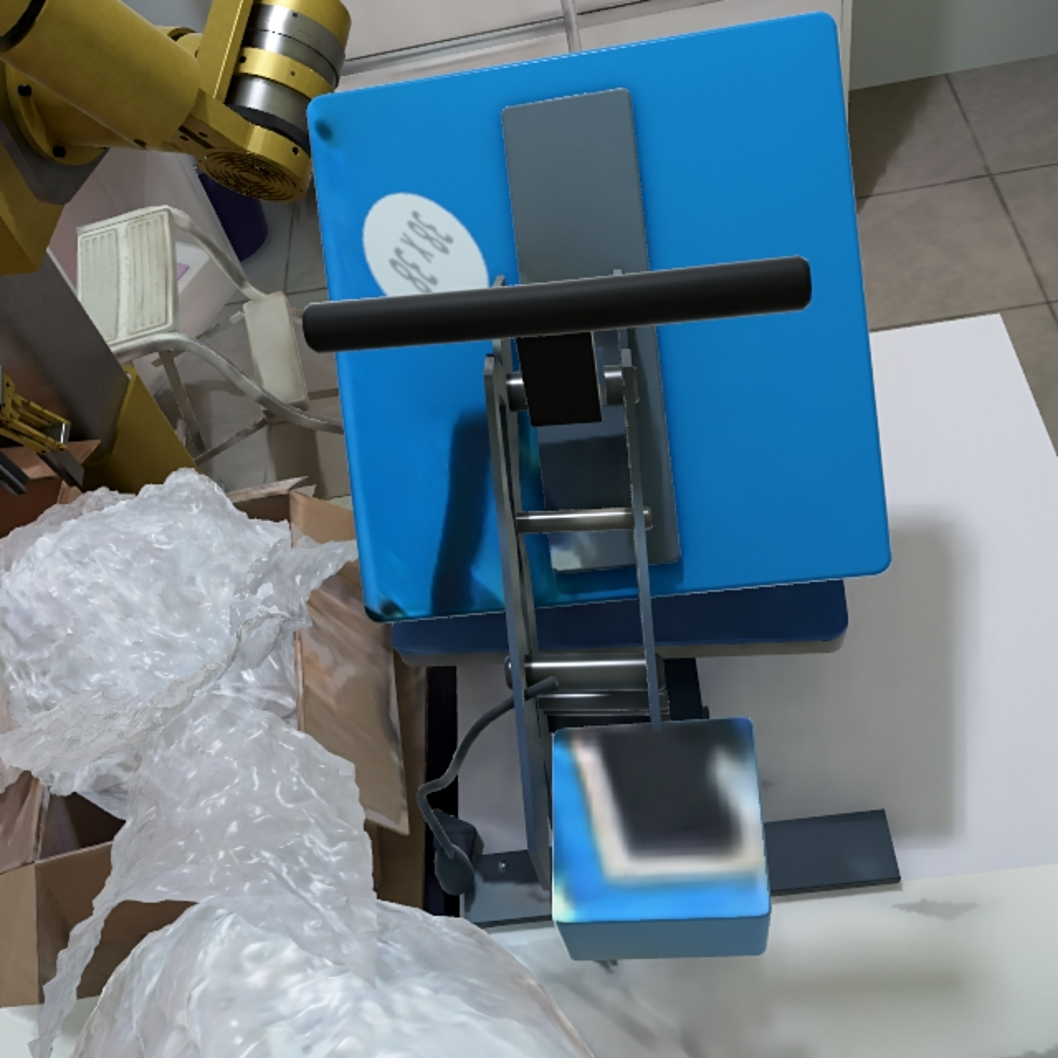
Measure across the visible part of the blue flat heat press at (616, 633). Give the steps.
Real size ≈ 62.4 cm
Edges: (557, 54), (650, 958)
Apparent size = √((650 − 557)² + (958 − 54)²) = 909 px
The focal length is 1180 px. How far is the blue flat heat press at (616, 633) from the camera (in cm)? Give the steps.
Distance = focal length × real size ÷ apparent size = 1180 × 62.4 ÷ 909 = 81.0 cm
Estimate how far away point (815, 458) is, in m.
0.851
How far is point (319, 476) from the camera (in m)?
2.334
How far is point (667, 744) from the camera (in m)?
0.712
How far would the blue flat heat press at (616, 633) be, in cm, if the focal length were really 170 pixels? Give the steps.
Distance = focal length × real size ÷ apparent size = 170 × 62.4 ÷ 909 = 11.7 cm
